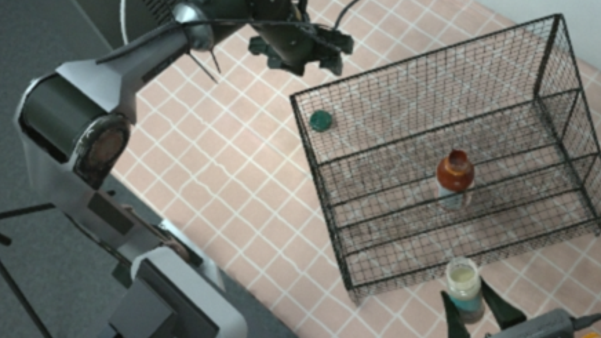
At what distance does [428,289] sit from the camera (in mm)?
980

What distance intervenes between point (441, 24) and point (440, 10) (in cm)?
2.7

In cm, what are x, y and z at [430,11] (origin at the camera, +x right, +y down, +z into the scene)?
(22.0, -26.6, 115.4)

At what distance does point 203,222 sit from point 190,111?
201mm

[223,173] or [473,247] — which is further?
[223,173]

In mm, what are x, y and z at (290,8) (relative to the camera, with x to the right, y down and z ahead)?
(-12, -189, 805)

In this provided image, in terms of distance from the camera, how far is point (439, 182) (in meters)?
0.90

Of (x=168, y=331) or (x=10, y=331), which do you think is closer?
(x=168, y=331)

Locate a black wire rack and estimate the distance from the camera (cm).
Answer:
(294, 104), 85.9 cm

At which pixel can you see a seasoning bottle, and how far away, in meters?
(470, 304), 0.760 meters

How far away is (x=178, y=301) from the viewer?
0.44 m

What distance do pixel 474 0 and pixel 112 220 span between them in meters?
0.71

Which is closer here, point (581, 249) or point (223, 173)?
point (581, 249)

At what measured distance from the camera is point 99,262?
1.90 meters

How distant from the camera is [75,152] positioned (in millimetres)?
626

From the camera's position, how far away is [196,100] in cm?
116.3

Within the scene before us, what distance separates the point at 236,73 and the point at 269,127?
0.403ft

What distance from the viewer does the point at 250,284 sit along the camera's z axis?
1025 millimetres

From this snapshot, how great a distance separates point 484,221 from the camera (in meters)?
1.00
